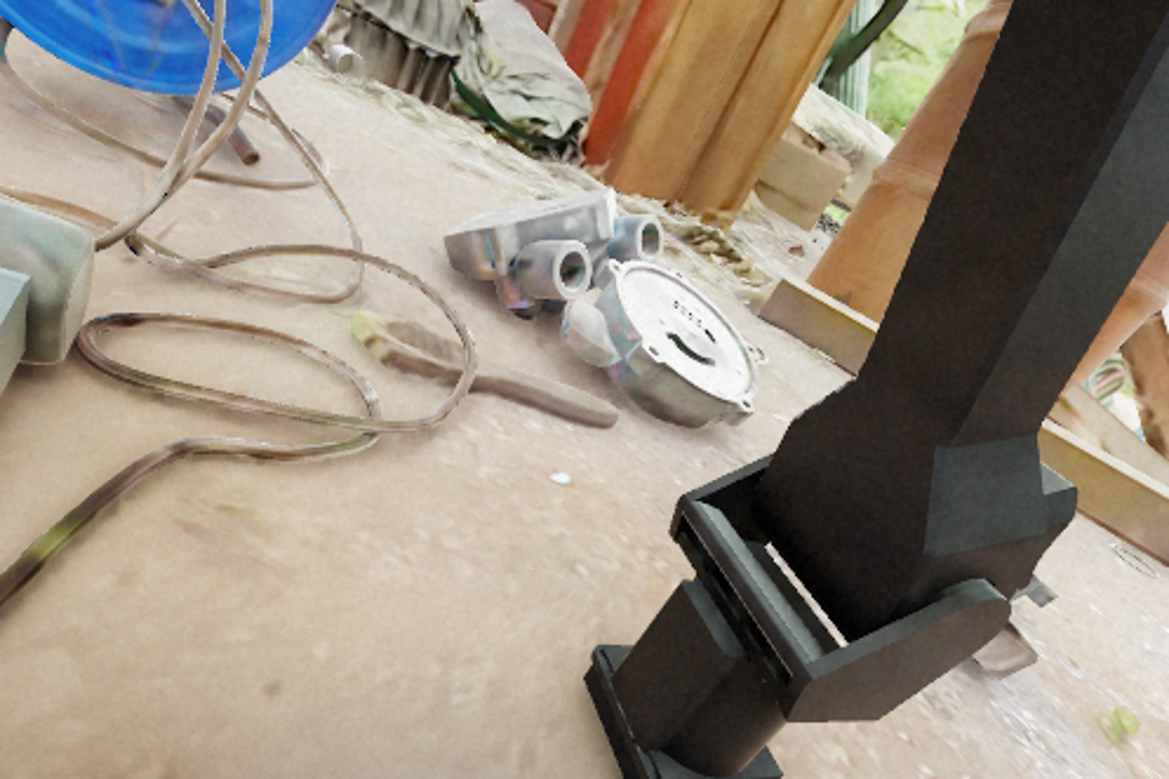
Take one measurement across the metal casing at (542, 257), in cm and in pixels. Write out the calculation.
Actual span ~ 20.0 cm
Edge pixels: (458, 272), (662, 237)
Span in the image = sqrt((662 - 458)**2 + (272 - 237)**2) = 207 px
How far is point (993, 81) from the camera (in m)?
0.162
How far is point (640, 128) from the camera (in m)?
1.603
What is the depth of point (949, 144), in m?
1.247
